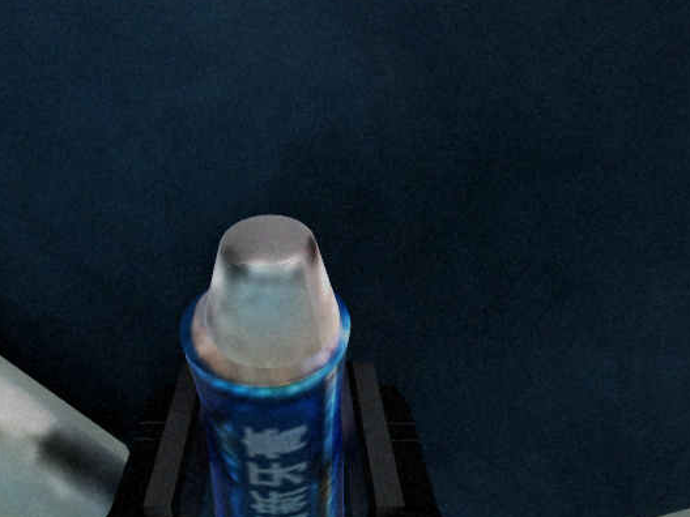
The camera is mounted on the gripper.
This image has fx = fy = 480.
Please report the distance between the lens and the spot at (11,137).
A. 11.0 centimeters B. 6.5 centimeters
A. 11.0 centimeters

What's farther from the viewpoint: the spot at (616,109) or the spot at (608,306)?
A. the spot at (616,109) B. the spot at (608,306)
B. the spot at (608,306)

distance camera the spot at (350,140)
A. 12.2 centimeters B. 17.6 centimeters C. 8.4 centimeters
A. 12.2 centimeters

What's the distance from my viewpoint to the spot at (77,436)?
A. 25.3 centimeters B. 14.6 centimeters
B. 14.6 centimeters

